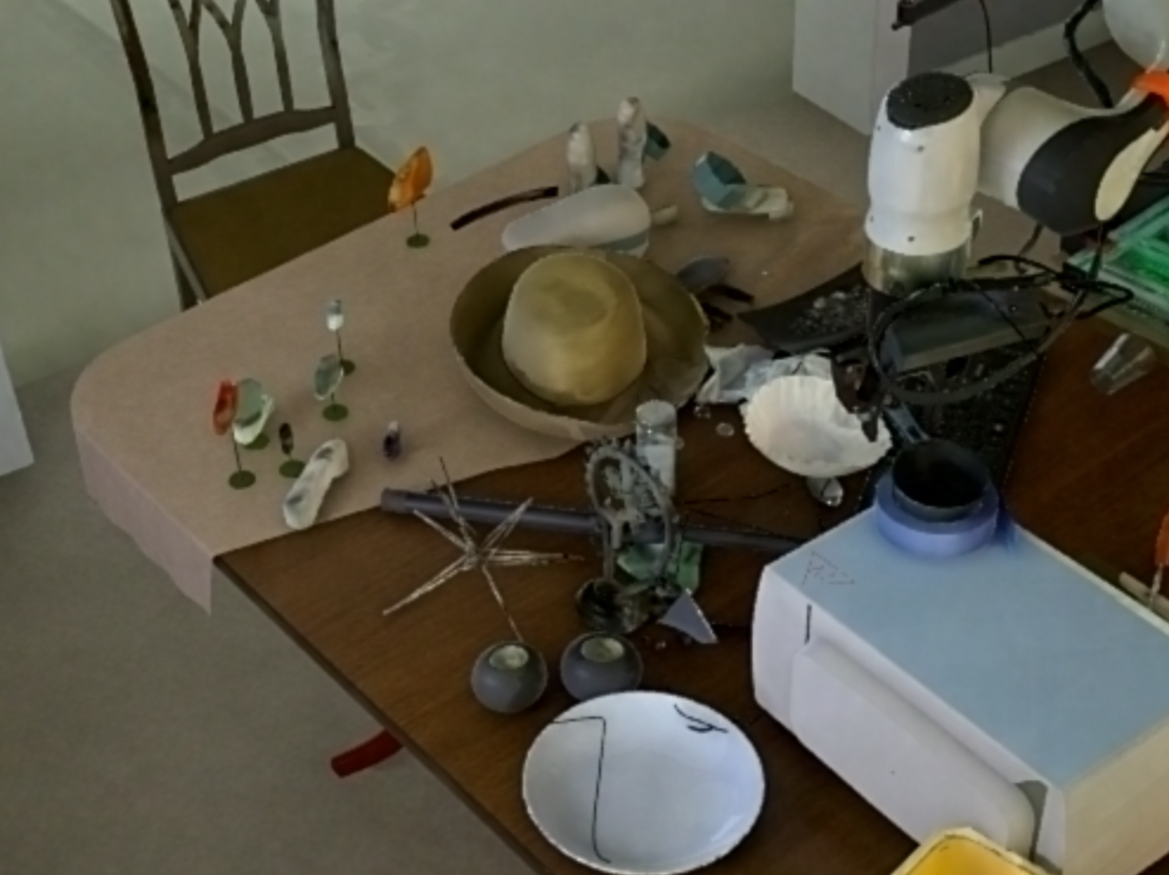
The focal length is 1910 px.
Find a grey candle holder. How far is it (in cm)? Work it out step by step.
Pixel: (604, 665)
Edge pixels: (561, 672), (638, 657)
Span in the image = sqrt((638 - 561)**2 + (672 - 657)**2) = 78 px
Actual span ~ 7.8 cm
Depth = focal length * actual span / span in the image = 1910 * 7.8 / 78 = 191.0 cm
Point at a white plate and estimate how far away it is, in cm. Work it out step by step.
Pixel: (604, 781)
Edge pixels: (522, 785), (763, 785)
Span in the image = 763 - 522 = 241 px
Actual span ~ 22.2 cm
Depth = focal length * actual span / span in the image = 1910 * 22.2 / 241 = 175.9 cm
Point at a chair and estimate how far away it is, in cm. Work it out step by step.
Pixel: (218, 221)
Edge pixels: (140, 106), (340, 57)
Span in the image = sqrt((340 - 140)**2 + (106 - 57)**2) = 206 px
Actual span ~ 37.1 cm
Depth = focal length * actual span / span in the image = 1910 * 37.1 / 206 = 344.0 cm
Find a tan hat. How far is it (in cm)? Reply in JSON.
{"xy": [550, 332], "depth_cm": 217.6}
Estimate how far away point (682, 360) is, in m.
2.300
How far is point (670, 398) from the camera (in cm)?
225.0
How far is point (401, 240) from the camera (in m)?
2.579
